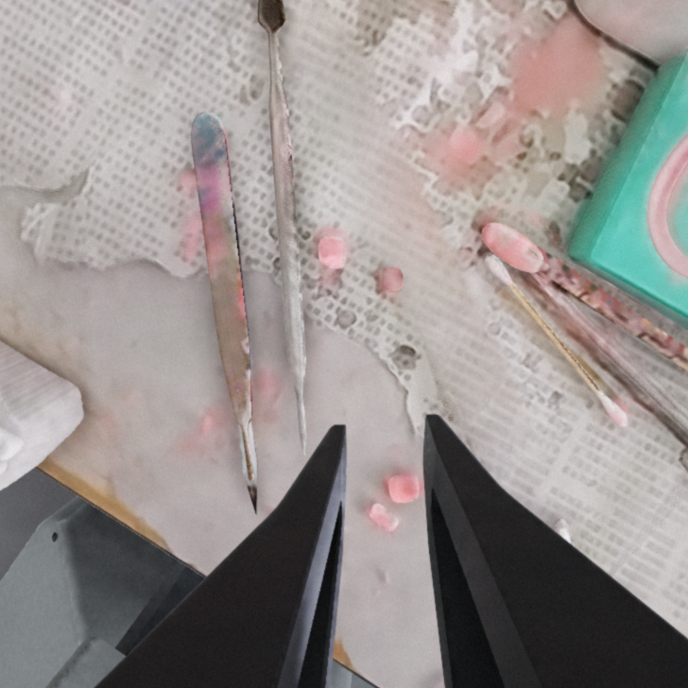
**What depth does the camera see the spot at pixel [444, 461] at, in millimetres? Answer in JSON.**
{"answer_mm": 85}

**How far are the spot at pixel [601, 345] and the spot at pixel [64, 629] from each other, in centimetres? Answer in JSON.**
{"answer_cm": 72.5}

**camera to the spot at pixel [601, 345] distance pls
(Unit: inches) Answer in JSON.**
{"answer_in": 6.1}

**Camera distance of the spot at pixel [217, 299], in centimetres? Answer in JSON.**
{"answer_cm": 16.8}

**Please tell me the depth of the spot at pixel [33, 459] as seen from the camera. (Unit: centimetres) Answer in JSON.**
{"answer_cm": 17.4}

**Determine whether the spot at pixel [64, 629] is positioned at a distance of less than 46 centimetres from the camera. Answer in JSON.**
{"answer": false}

